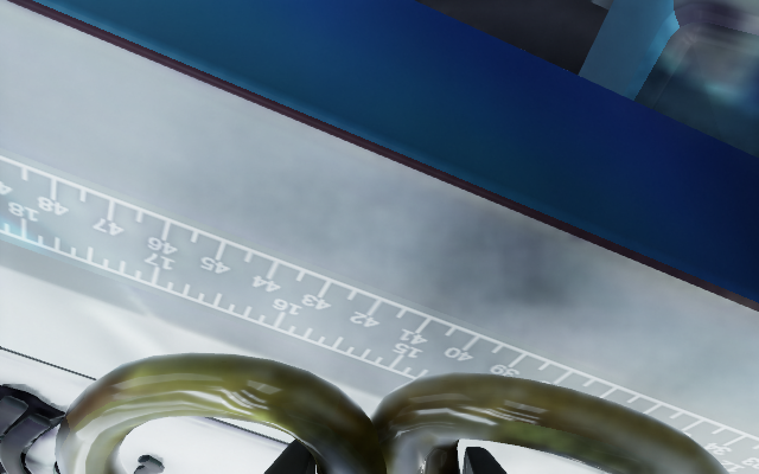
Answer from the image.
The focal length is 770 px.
What about the surface at (712, 308), within 100 mm of the jaw tips? Yes or no?
Yes.
how far till the fingertips are even with the surface at (565, 279)
Report lengths in millimeters. Tell me briefly.
Roughly 24 mm.
Quick one: lateral offset from the jaws to the surface at (565, 279) in millimeters? Tell me briefly.
Should be 29 mm right.
Tell me whether the jaws would still fall short of the surface at (470, 441) once pushed 90 mm along their axis. Yes or no?
No.
From the wrist camera's point of view, how high or low is the surface at (565, 279) relative to the gripper's aim in millimeters? Tell me briefly.
Roughly 20 mm up.
